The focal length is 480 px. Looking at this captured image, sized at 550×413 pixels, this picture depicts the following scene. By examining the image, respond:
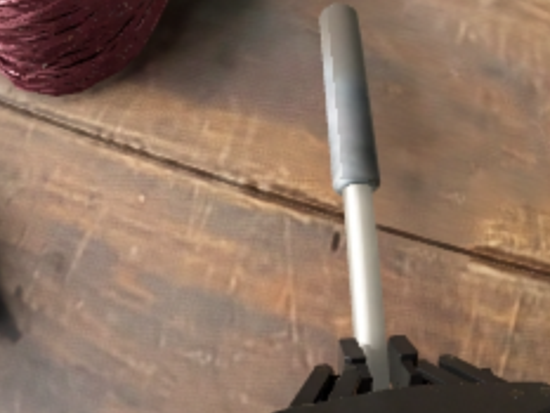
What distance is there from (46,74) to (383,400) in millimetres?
259

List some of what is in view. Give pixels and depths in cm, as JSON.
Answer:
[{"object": "red mallet", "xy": [357, 187], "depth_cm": 21.4}, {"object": "dark red wire coil", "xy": [34, 1], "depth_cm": 22.2}]

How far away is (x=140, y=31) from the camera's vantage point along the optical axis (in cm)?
29.3

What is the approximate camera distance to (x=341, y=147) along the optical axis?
219 millimetres

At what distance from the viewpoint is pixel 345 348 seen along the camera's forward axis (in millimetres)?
179

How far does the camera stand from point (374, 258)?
0.202 m

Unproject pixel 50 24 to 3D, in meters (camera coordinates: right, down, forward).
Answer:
(-0.125, -0.096, 0.230)

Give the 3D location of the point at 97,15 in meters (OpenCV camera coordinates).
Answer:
(-0.102, -0.106, 0.244)

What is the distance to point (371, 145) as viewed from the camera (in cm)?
22.0

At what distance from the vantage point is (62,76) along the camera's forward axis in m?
0.273

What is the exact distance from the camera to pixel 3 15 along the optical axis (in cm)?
22.1

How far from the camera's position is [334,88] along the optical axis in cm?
23.3
